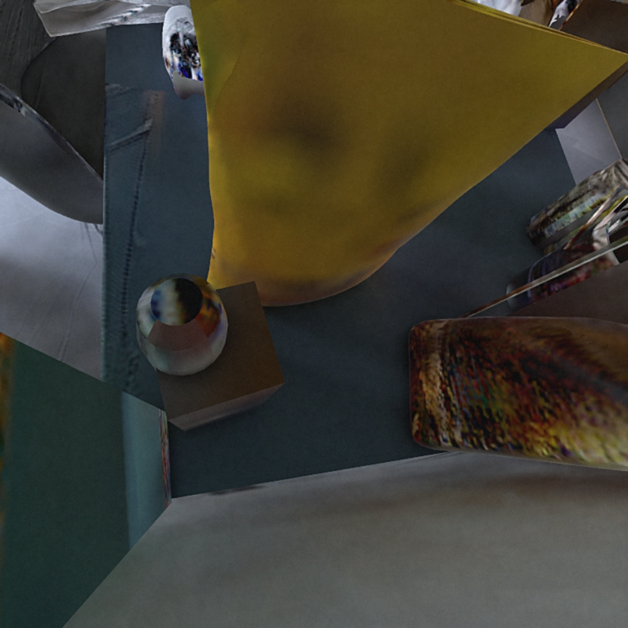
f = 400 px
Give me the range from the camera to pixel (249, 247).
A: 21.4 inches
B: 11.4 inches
B
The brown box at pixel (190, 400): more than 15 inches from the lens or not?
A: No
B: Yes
A
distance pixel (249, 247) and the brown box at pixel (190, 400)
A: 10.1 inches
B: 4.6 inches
B
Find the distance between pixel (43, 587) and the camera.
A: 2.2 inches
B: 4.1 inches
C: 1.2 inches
B
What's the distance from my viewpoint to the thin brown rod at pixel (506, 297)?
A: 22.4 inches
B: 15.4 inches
B
